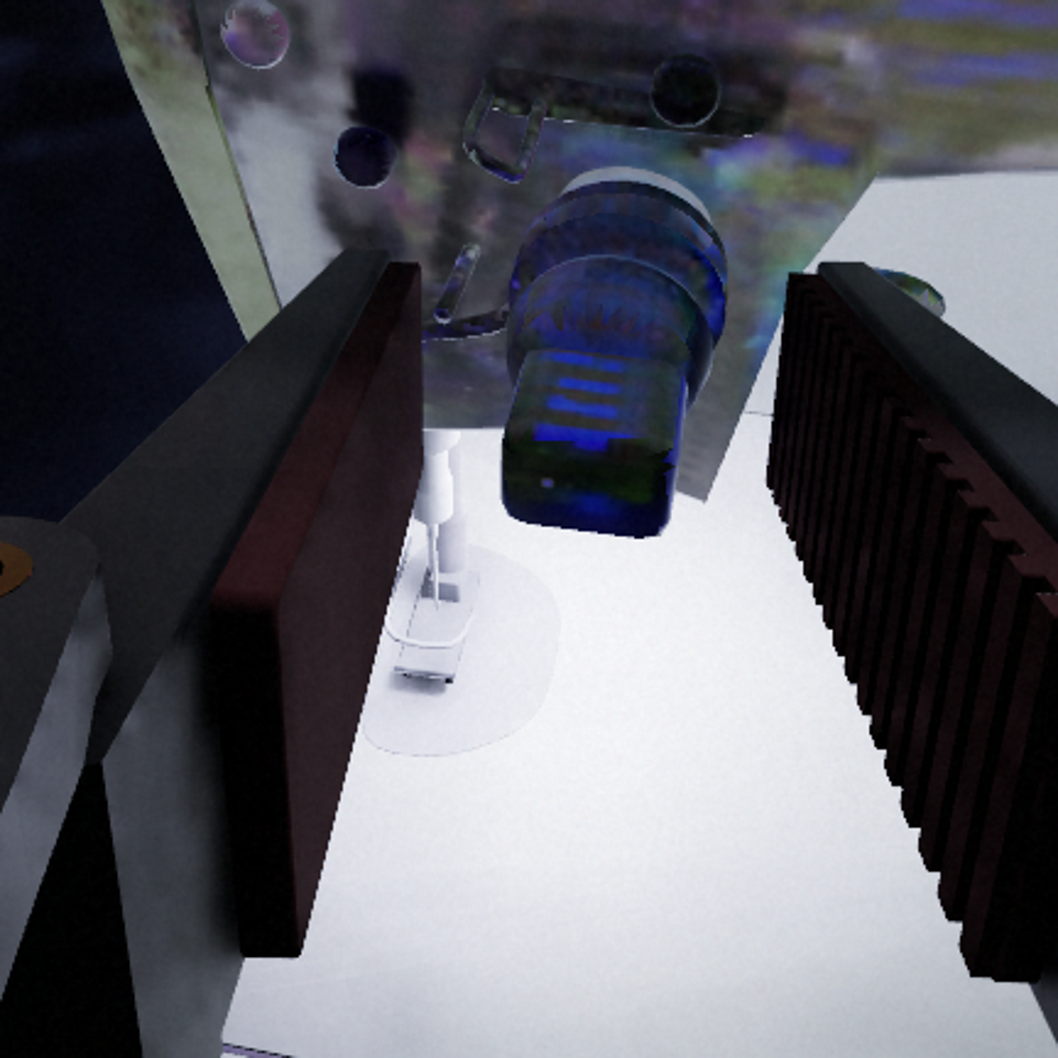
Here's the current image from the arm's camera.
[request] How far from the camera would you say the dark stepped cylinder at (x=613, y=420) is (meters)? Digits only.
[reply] 0.117
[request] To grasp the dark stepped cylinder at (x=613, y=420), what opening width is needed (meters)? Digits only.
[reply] 0.017
